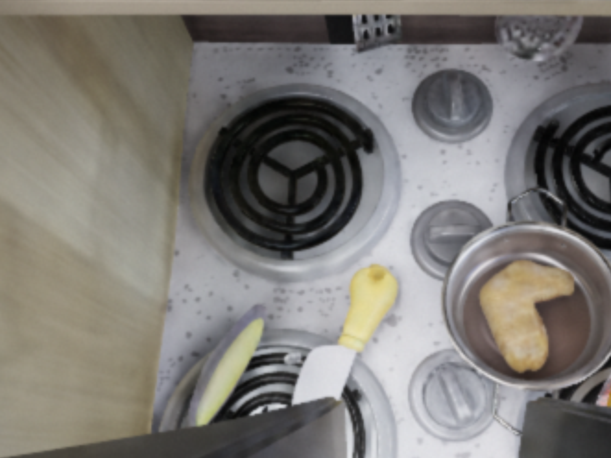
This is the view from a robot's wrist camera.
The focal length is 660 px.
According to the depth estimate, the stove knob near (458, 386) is 35.6 centimetres from the camera.
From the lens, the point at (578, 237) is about 36.0 centimetres away.
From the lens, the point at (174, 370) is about 40.5 centimetres away.
